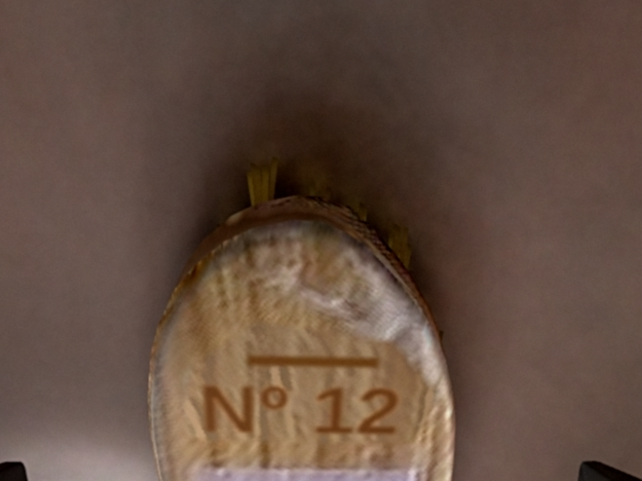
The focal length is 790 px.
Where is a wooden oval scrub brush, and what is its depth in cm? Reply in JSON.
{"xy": [271, 334], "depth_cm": 14.1}
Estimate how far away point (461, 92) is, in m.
0.144
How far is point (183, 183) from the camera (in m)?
0.153
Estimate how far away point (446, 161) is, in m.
0.152
